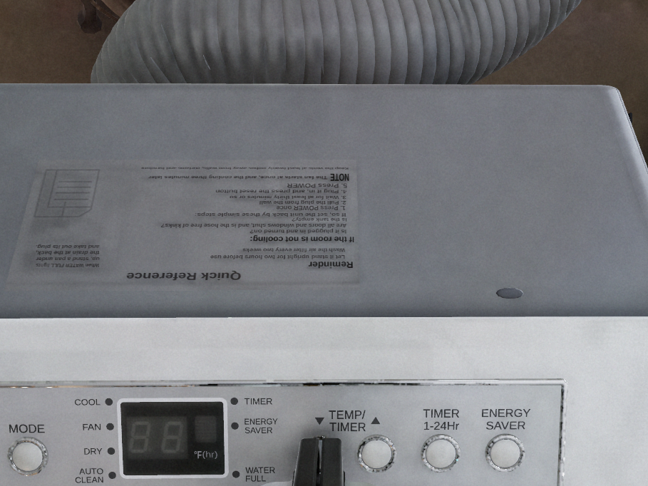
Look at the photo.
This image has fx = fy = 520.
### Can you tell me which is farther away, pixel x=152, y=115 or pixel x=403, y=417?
pixel x=152, y=115

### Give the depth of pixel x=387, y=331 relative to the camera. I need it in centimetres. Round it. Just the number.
20

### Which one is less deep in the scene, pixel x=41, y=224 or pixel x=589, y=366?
pixel x=589, y=366

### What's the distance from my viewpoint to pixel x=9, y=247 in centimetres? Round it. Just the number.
23

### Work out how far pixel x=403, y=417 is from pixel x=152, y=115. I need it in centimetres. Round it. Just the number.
18

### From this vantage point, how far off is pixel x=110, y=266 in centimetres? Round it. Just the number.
23

